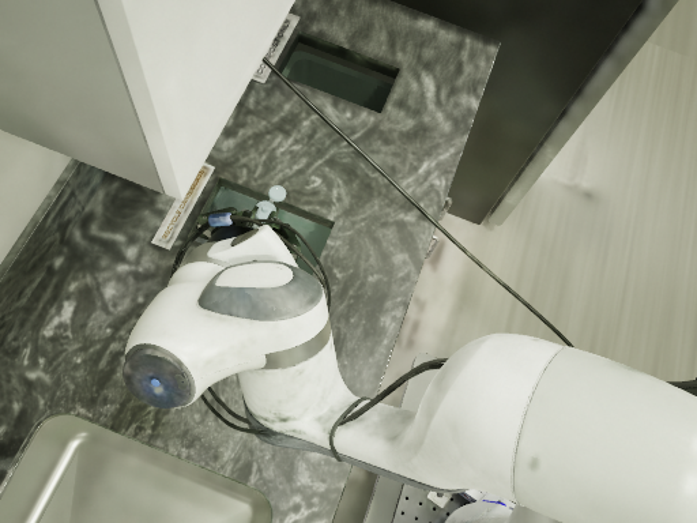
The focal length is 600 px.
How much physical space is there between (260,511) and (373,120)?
2.515 ft

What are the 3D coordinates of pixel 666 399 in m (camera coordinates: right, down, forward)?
(0.183, 0.080, 0.345)

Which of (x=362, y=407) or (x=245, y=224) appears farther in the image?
(x=245, y=224)

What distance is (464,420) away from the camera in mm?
384

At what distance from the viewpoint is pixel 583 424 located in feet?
1.130

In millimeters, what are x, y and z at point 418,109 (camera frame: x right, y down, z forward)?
(144, -313, 1233)

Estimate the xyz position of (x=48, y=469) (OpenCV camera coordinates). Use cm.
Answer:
(-51.1, 35.3, 101.8)

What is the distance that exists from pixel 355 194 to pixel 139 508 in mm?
677

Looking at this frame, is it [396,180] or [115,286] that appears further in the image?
[396,180]

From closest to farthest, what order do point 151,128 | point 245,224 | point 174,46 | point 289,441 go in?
point 174,46 → point 151,128 → point 289,441 → point 245,224

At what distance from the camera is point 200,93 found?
0.529 meters

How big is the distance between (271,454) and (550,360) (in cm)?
66.6

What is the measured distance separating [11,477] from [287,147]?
0.719 m

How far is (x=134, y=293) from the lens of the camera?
3.347ft

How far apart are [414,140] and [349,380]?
1.646ft

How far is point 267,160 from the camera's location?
45.18 inches

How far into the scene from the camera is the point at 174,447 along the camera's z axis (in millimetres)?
935

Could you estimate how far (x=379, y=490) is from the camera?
1.057 m

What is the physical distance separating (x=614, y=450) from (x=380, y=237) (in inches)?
31.44

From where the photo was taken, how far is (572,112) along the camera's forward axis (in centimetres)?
150.1

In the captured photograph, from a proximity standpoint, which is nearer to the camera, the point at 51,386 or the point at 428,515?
the point at 51,386

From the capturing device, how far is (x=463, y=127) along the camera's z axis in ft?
4.031

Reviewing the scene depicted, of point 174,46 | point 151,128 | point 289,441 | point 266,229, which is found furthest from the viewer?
point 266,229
